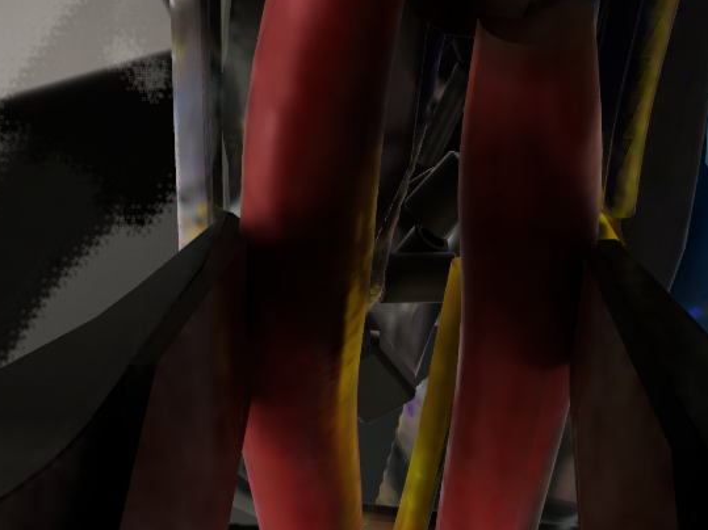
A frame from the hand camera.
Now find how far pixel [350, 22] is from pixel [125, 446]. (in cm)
It's about 4.5 centimetres.

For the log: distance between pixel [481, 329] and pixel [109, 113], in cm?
Estimated: 11.2 centimetres.

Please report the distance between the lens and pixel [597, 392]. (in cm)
12.5 centimetres or so.

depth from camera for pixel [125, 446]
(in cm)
Approximately 9.3 centimetres.

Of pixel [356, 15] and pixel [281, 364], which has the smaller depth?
Pixel [356, 15], it seems.

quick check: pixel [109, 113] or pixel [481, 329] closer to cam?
Pixel [481, 329] sits closer.

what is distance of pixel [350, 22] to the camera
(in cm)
Roughly 11.2 centimetres from the viewpoint.

